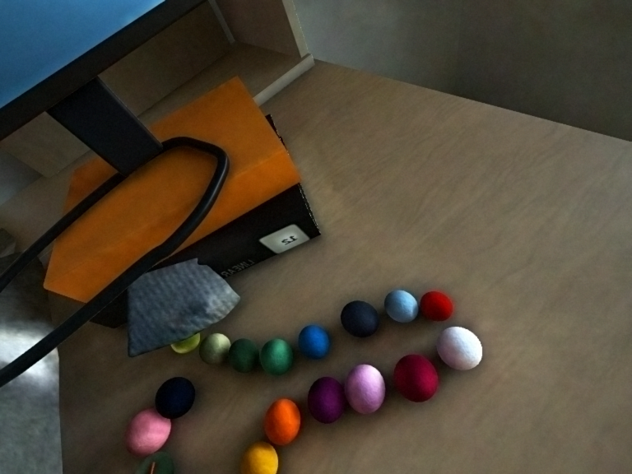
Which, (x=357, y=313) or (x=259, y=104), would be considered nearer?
(x=357, y=313)

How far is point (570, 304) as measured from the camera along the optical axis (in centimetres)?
18.0

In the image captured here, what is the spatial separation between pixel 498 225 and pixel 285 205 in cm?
18.0

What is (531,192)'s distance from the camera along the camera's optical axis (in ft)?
0.750

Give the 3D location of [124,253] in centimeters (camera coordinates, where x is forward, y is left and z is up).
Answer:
(24.3, 16.8, -1.4)

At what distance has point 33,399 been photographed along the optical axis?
0.203m

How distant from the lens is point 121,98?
0.521 meters

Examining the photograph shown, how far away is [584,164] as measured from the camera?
0.746 feet

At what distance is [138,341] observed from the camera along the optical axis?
218 millimetres

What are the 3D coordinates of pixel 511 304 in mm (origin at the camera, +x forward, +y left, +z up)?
(190, -135, -47)

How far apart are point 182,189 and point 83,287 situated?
127mm

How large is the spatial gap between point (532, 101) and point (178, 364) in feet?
4.385

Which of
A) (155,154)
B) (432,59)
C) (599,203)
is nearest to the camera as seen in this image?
(599,203)

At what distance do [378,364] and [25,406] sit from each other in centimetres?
25.0

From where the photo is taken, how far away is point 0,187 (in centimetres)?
52.5

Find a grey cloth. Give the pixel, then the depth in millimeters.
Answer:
(156,313), 225 millimeters

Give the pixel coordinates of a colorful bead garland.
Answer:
(170, 393)

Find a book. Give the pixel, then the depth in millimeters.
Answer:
[253,239], 248 millimeters

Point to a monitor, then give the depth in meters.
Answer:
(33,59), 0.193 meters

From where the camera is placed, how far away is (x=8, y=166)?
0.516 metres

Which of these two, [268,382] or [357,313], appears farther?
[268,382]
